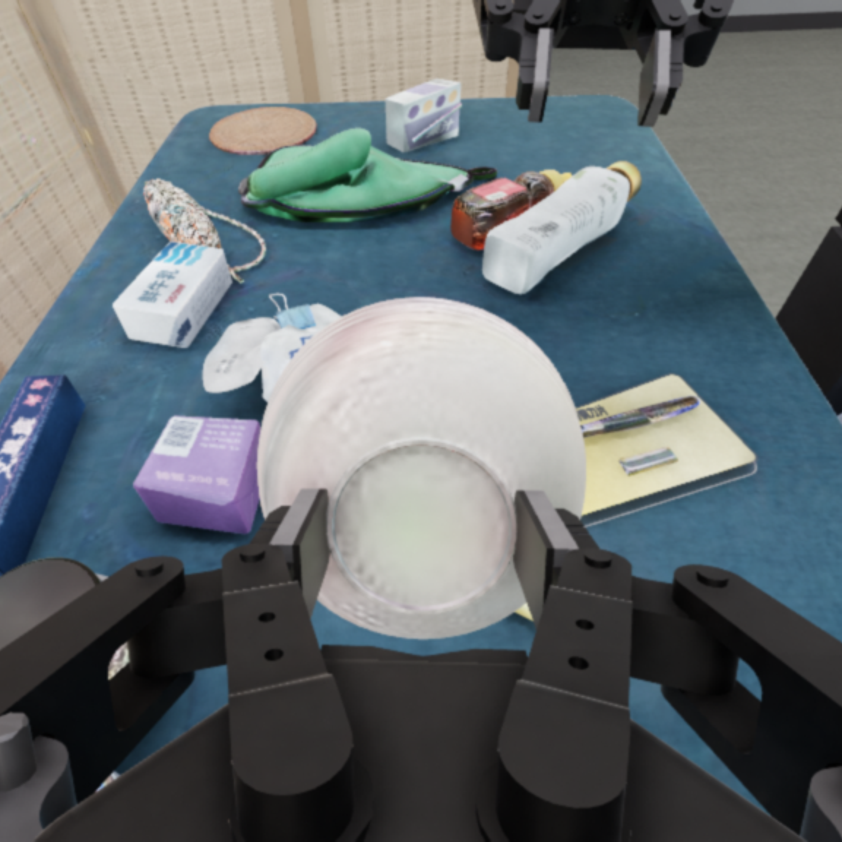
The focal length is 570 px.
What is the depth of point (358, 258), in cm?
61.4
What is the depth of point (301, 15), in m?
1.141
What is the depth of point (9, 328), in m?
1.098
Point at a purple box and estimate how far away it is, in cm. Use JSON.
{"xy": [222, 488], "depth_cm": 36.3}
